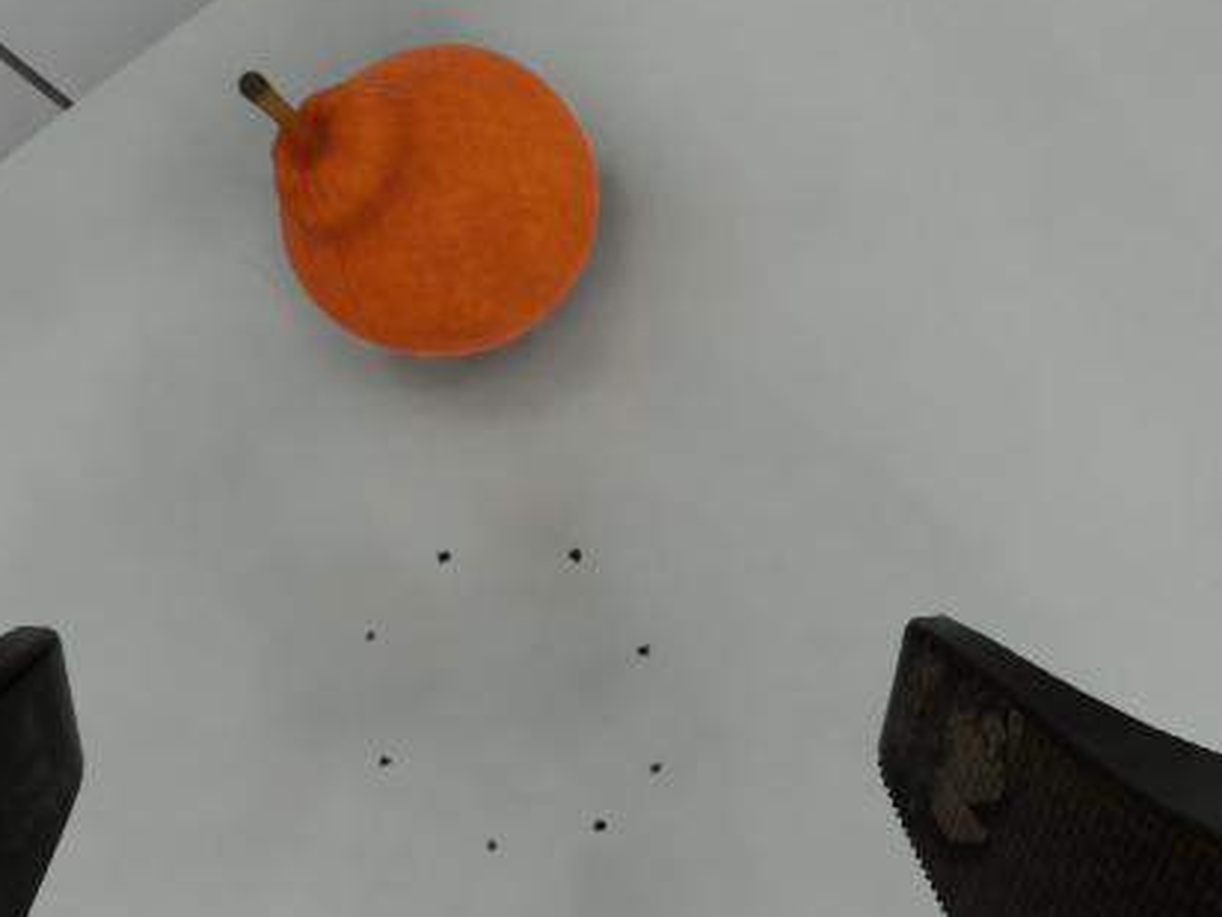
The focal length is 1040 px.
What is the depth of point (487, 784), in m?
0.252
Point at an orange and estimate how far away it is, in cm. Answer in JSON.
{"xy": [401, 179], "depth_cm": 22.8}
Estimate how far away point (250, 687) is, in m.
0.283
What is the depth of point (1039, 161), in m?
0.248
